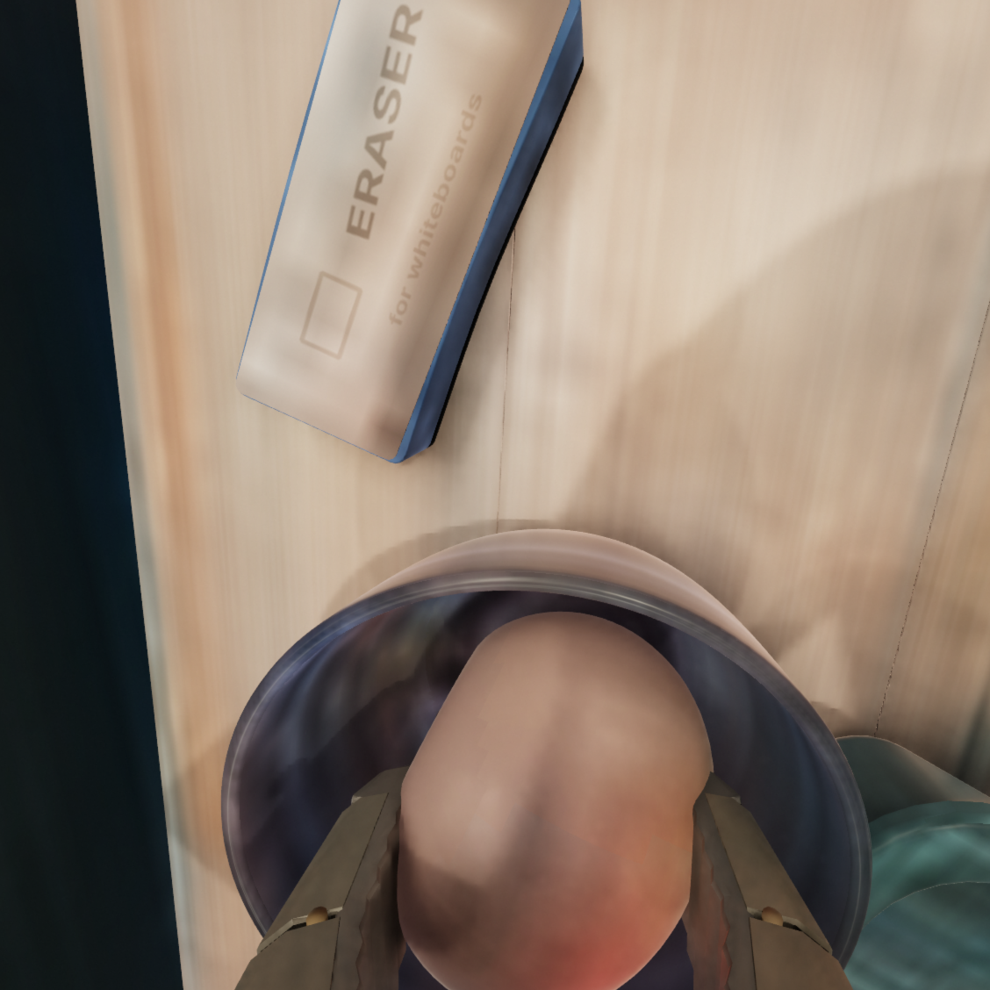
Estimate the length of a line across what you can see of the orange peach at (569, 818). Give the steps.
Actual size ≈ 6.0 cm
Edges: (402, 787), (692, 841)
Size in pixels = √((692 - 402)² + (841 - 787)²) = 295 px
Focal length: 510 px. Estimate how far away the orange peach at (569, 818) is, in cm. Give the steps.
Distance = focal length · actual size / size in pixels = 510 · 6.0 / 295 = 10.4 cm
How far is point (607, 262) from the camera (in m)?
0.163
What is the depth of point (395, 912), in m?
0.102
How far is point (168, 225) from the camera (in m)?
0.174
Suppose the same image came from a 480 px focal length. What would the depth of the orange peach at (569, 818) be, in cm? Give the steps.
Distance = focal length · actual size / size in pixels = 480 · 6.0 / 295 = 9.8 cm
